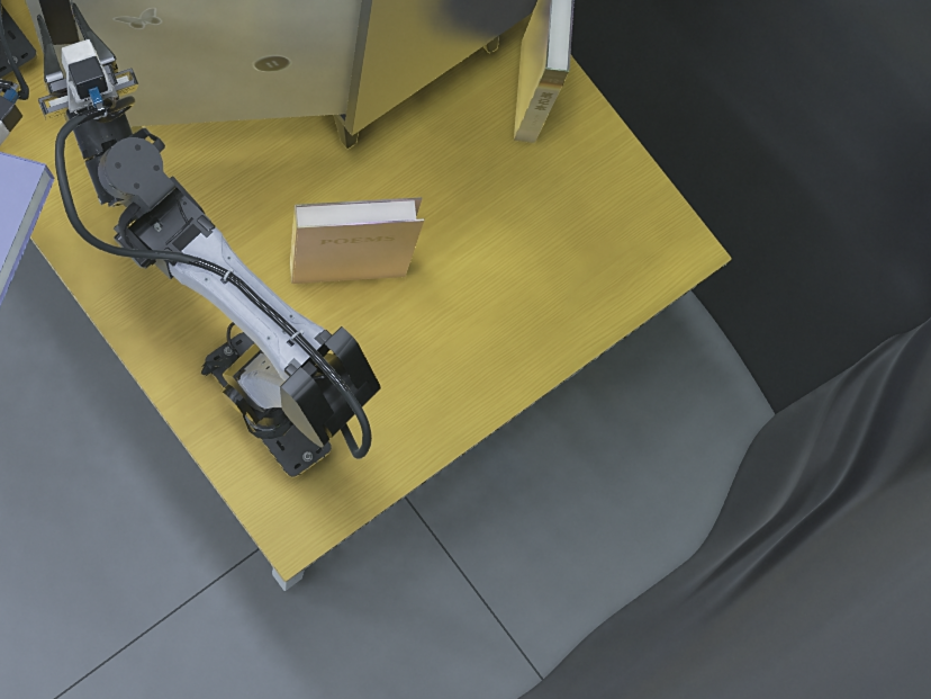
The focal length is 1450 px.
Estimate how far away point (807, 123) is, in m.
2.215
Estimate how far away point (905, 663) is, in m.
1.047
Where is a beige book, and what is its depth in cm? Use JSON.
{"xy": [541, 92], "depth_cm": 190.4}
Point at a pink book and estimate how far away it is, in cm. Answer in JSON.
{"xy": [355, 253], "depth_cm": 187.5}
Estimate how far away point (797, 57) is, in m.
2.107
